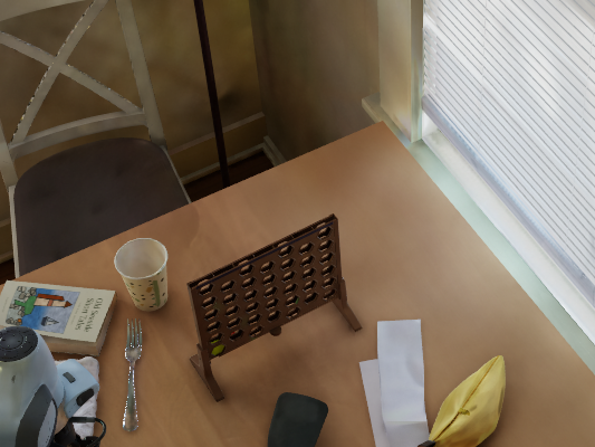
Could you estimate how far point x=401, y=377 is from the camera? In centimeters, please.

219 cm

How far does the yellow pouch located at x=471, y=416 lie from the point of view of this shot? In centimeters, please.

206 cm

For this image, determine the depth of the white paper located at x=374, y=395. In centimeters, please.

217 cm

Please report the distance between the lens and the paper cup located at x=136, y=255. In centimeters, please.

230 cm

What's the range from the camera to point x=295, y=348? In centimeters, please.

225 cm

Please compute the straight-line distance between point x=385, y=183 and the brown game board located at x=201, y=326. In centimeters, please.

54 cm

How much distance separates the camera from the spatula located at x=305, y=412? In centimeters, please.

211 cm

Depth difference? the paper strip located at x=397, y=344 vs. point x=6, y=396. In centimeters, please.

50 cm

